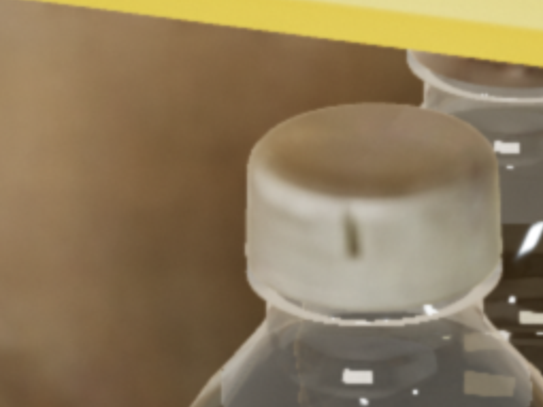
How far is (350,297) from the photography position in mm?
416

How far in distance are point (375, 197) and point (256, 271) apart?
2.0cm

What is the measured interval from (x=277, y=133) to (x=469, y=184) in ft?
0.084

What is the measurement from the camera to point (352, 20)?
0.753 ft

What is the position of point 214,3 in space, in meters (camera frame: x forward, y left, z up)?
(0.232, 0.004, 0.013)

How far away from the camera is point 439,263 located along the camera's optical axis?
1.366ft

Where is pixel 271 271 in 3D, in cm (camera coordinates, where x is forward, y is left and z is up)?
(42.1, 0.0, -0.8)

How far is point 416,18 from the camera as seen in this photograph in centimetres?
22.8

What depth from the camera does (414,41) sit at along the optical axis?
0.229 m

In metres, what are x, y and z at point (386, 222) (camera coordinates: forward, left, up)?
(0.412, -0.013, -0.002)

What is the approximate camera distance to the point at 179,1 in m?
0.233

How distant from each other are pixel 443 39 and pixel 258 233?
0.195 meters

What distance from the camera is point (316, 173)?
41.9 centimetres

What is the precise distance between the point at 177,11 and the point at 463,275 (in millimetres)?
189

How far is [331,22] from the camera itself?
230 millimetres

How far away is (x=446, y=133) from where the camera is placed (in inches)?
16.84
